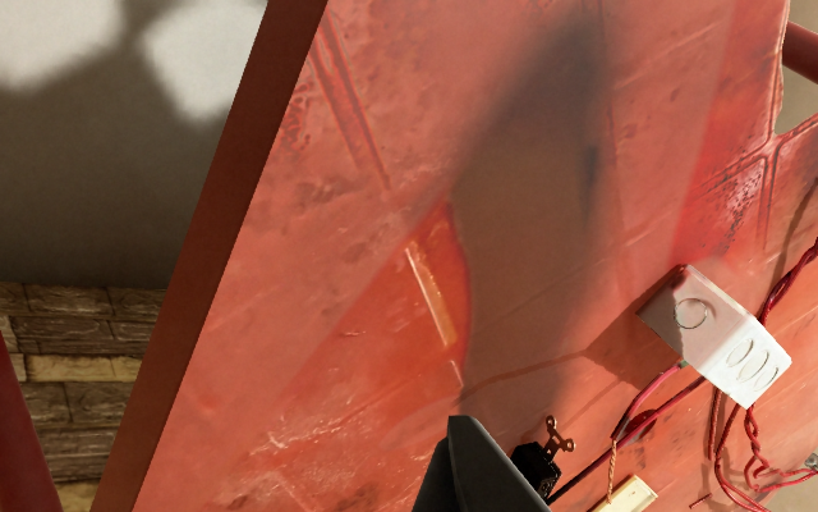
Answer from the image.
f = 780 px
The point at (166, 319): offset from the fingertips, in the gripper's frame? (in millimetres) left by 120mm; down by 130mm; forward by 243mm
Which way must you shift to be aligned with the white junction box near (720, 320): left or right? right
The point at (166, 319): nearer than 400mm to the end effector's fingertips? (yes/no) yes
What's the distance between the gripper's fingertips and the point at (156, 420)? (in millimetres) 308mm
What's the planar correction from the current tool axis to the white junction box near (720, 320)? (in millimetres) right by 184mm; down by 186mm
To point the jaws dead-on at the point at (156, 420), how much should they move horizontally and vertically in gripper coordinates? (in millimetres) left by 125mm; down by 173mm
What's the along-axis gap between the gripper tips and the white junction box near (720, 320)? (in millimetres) 333mm
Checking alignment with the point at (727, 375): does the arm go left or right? right
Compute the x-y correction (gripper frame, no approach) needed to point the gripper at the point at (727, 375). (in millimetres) right by 196mm; down by 227mm
